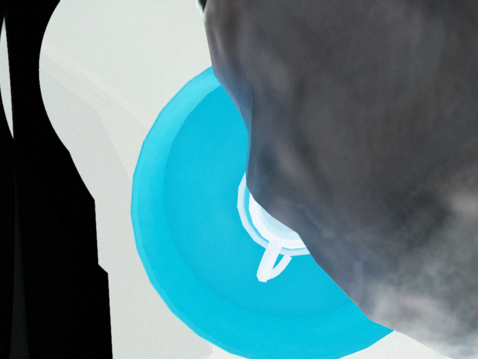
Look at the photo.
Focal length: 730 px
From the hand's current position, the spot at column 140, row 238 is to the left.
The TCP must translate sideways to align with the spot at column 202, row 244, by 2.1 centimetres to the left.
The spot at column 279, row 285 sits 3.8 centimetres from the gripper's fingertips.
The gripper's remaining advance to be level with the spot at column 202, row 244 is 3.4 centimetres.
